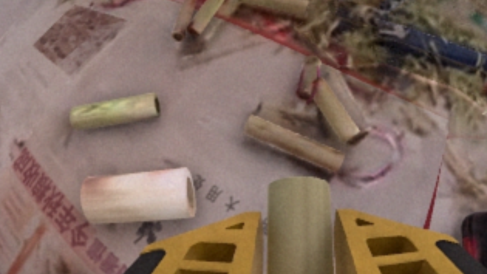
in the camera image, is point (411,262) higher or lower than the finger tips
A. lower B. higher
A

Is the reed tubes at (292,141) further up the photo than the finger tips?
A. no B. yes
B

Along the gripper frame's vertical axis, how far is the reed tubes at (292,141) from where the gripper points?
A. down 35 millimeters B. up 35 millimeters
A

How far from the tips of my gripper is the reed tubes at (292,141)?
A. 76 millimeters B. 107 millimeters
B

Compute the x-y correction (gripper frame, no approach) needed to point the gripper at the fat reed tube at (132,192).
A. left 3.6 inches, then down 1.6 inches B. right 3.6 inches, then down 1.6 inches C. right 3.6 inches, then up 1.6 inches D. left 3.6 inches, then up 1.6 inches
A

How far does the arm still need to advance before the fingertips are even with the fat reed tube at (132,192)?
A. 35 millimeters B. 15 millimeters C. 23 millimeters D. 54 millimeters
D

